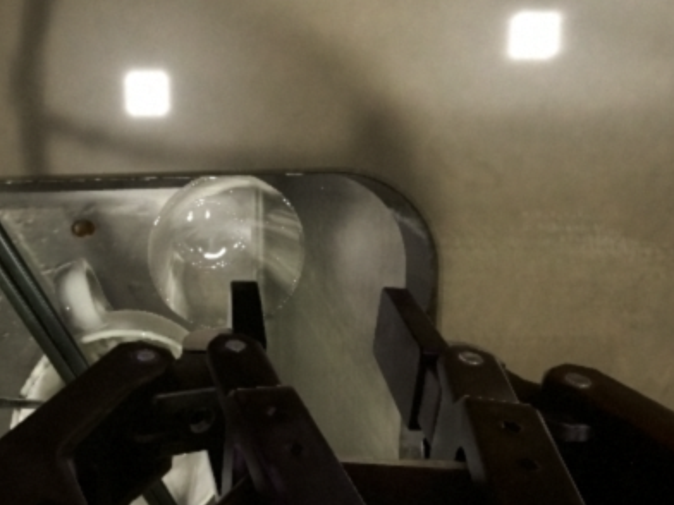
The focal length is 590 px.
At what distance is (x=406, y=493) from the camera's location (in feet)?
0.304

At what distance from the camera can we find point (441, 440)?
0.120 metres

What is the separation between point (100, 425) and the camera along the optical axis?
0.091 metres

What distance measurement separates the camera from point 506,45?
189 millimetres

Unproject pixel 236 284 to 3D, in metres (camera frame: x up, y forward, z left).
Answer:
(-0.009, 0.159, 0.030)

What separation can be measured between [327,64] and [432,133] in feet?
0.124

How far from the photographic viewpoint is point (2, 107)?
137mm

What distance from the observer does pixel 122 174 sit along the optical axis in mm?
152

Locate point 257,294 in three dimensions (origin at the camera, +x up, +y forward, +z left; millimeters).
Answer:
(-11, 153, 23)

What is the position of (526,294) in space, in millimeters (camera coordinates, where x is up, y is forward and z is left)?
(-13, 206, -55)

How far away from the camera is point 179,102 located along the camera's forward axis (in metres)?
0.155

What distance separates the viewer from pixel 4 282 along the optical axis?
9.14 inches

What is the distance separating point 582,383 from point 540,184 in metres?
0.087

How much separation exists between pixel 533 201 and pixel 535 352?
4.9 cm

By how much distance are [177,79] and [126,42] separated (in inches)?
0.66

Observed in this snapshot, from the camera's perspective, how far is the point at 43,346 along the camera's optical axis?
0.243 m
